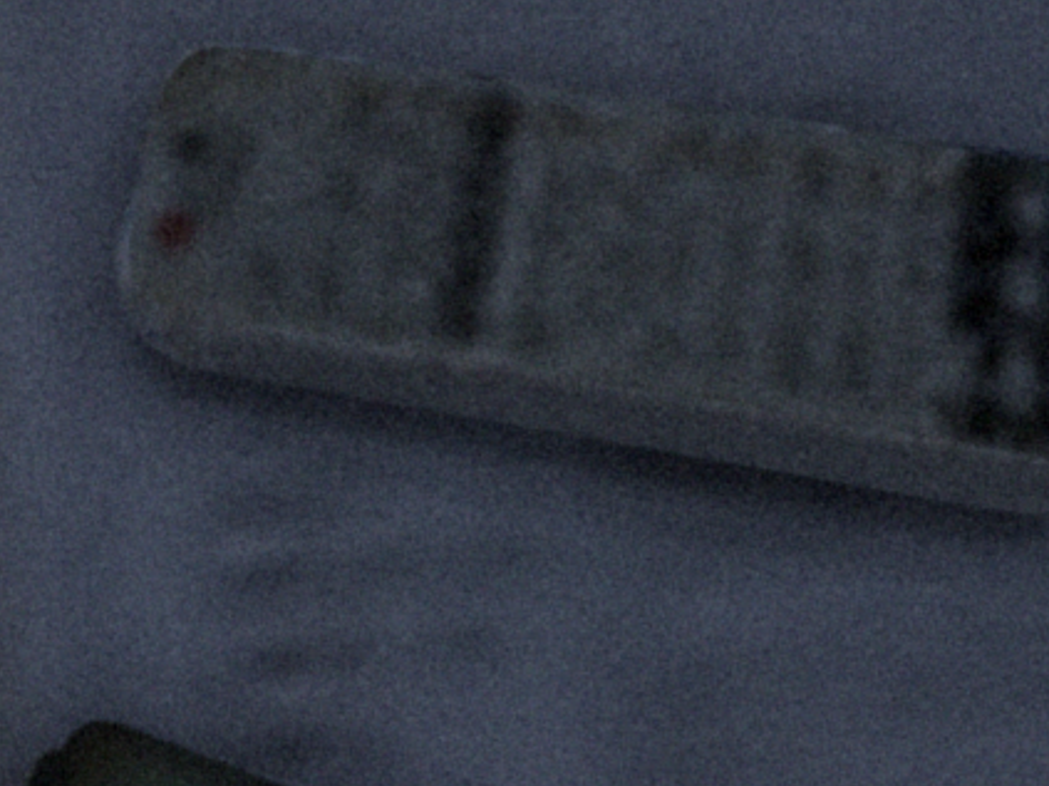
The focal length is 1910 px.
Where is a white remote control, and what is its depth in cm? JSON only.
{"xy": [727, 331], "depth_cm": 25.8}
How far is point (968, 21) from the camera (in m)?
0.298
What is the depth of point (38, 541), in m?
0.272
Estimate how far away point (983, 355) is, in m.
0.258
